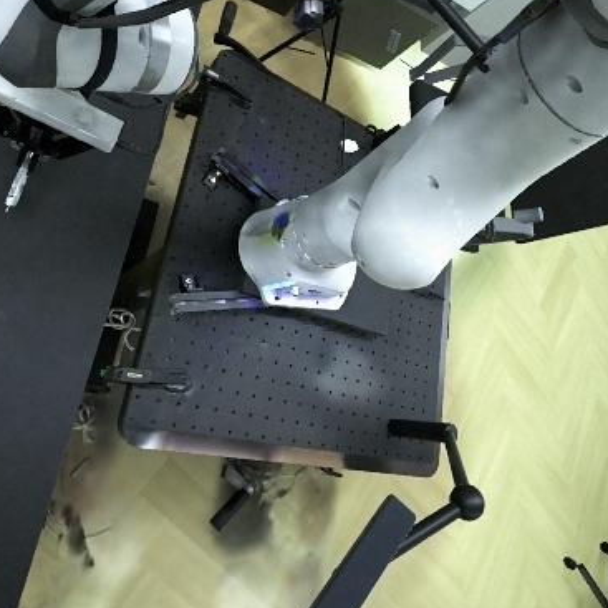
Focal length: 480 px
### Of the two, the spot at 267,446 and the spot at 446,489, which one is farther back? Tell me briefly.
The farther one is the spot at 446,489.

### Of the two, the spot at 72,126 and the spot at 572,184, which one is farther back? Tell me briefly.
The farther one is the spot at 572,184.

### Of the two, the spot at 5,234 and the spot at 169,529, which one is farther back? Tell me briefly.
The farther one is the spot at 169,529.

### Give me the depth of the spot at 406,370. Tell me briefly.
Approximately 0.994 meters.

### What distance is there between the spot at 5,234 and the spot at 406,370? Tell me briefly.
Close to 0.731 meters.

